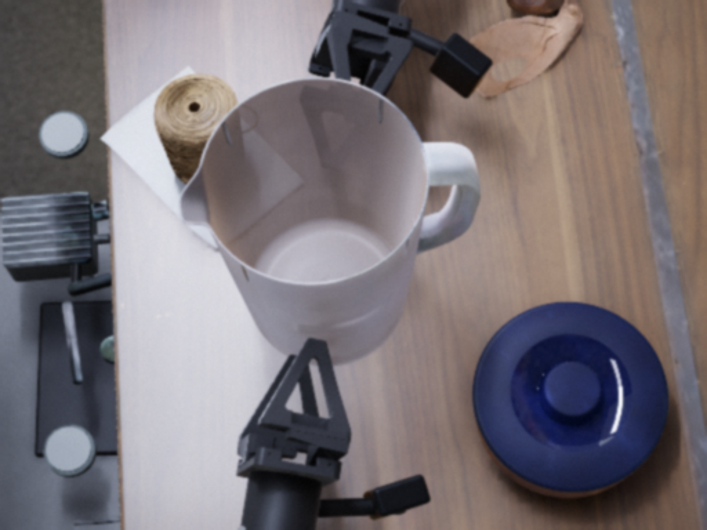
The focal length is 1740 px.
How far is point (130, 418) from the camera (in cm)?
145.4
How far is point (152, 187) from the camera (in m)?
1.519
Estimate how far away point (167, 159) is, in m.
1.529
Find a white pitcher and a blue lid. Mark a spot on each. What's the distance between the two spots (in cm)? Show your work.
White pitcher: pixel (272, 189), depth ≈ 141.2 cm
Blue lid: pixel (590, 398), depth ≈ 138.2 cm
Difference across the image ≈ 30.4 cm
Depth difference = 141.2 − 138.2 = 3.0 cm
Total distance = √(difference across the image² + depth difference²) = √(30.4² + 3.0²) = 30.5 cm
